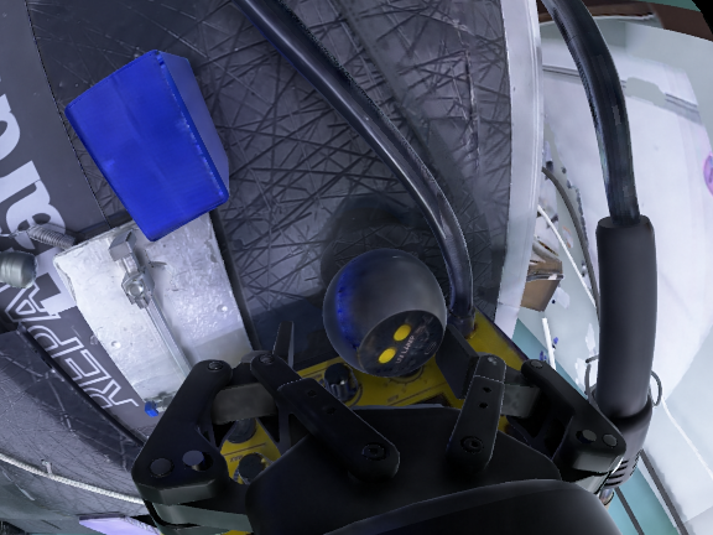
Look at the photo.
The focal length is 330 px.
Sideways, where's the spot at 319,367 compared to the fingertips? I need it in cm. Left: 2.4 centimeters.
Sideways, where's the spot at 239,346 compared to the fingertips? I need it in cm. Left: 7.0 centimeters.
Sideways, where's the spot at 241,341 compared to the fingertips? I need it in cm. Left: 6.8 centimeters.
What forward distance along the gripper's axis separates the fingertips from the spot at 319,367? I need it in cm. Roughly 1.9 centimeters.
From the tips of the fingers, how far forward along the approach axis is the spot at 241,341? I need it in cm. Roughly 0.9 centimeters.
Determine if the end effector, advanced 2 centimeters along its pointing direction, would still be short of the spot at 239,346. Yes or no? No.
